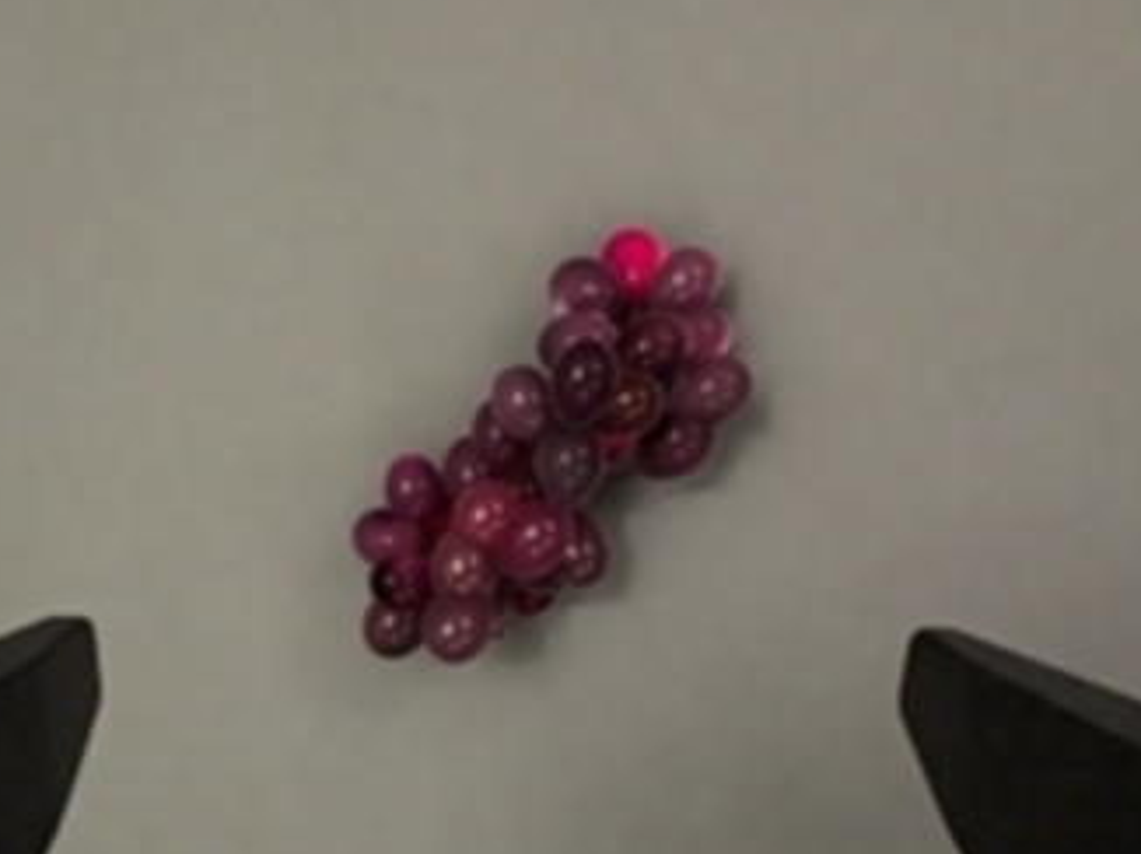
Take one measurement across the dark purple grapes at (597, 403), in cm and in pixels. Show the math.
Actual size ≈ 13.6 cm
Endpoints: (385, 657), (717, 261)
Size in the image = √((717 − 385)² + (657 − 261)²) = 517 px
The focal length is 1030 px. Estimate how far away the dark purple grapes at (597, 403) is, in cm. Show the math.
Distance = focal length × actual size ÷ size in the image = 1030 × 13.6 ÷ 517 = 27.1 cm
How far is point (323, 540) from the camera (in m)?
0.32
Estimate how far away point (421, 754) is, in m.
0.31
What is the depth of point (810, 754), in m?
0.28
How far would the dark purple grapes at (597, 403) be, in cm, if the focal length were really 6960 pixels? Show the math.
Distance = focal length × actual size ÷ size in the image = 6960 × 13.6 ÷ 517 = 183.1 cm
